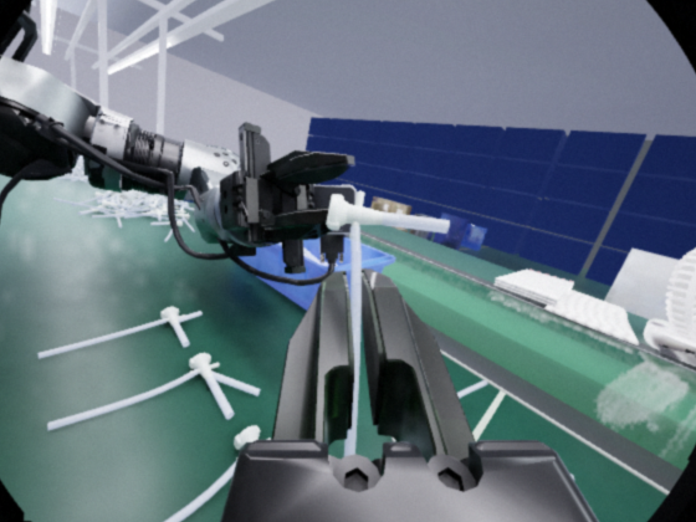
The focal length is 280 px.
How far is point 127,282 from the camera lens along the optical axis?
0.910ft

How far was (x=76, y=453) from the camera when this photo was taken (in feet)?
0.431

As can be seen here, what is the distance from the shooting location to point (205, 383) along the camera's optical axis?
186mm

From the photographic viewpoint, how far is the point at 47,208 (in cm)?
42.2

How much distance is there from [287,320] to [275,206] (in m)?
0.114

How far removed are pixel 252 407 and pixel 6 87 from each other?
0.861 feet

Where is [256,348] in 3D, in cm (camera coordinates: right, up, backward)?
(-7.6, -7.1, -23.0)

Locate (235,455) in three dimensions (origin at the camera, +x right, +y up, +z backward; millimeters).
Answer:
(-60, -102, -148)

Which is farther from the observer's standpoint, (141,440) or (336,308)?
(141,440)

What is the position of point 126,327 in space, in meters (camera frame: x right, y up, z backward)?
(-0.176, -0.051, -0.217)

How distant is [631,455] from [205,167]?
0.423 metres

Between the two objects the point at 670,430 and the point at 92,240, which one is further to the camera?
the point at 92,240

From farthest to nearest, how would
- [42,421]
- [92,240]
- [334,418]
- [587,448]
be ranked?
[92,240], [587,448], [42,421], [334,418]

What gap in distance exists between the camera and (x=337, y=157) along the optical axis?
13.7 cm

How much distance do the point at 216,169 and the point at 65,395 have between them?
7.92 inches

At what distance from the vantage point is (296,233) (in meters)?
0.163

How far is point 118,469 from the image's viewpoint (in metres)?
0.130

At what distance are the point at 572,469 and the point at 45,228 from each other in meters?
0.597

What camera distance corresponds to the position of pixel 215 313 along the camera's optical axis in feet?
0.861

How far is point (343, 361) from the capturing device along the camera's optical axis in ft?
0.192

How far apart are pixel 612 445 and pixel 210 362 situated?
1.022 ft

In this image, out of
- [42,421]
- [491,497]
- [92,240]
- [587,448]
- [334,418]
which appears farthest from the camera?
[92,240]
